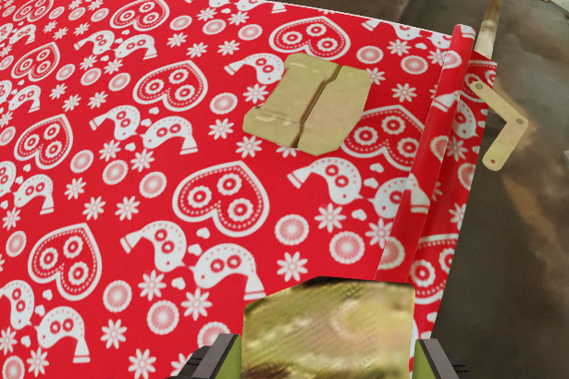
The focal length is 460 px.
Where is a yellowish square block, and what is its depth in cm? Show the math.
Position in the image: (297, 354)
Endpoints: (241, 365), (409, 373)
Size in the image = sqrt((409 - 241)**2 + (373 - 365)**2) = 168 px
True size ~ 5.8 cm
Distance from the camera = focal length * true size / size in the image = 460 * 5.8 / 168 = 15.9 cm
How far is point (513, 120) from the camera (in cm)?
28.6
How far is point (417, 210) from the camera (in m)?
0.255
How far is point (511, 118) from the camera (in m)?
0.286
